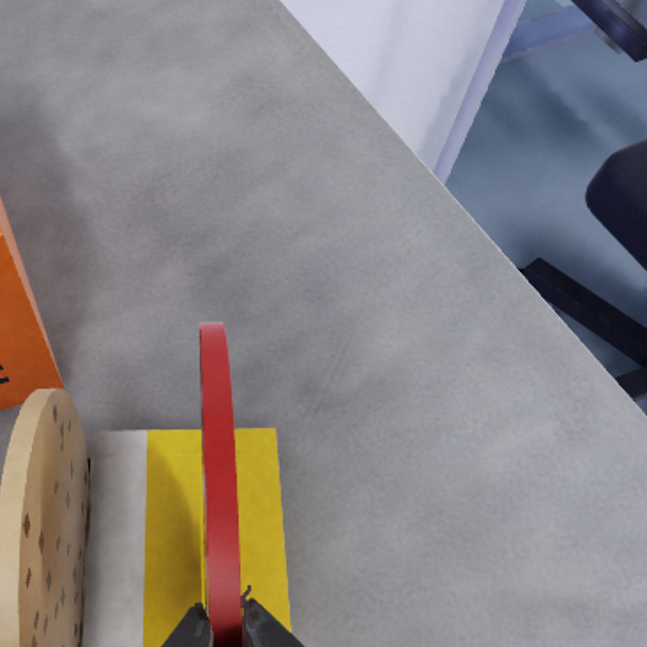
Prompt: how much to nudge the hand left or right for the perforated disc @ column 55, row 578
A: right 2 inches
B: left 2 inches
Response: B

Prompt: What's the along-axis gap between the gripper tips and the perforated disc @ column 55, row 578?
A: 1 inch
B: 4 inches
C: 2 inches
Response: C

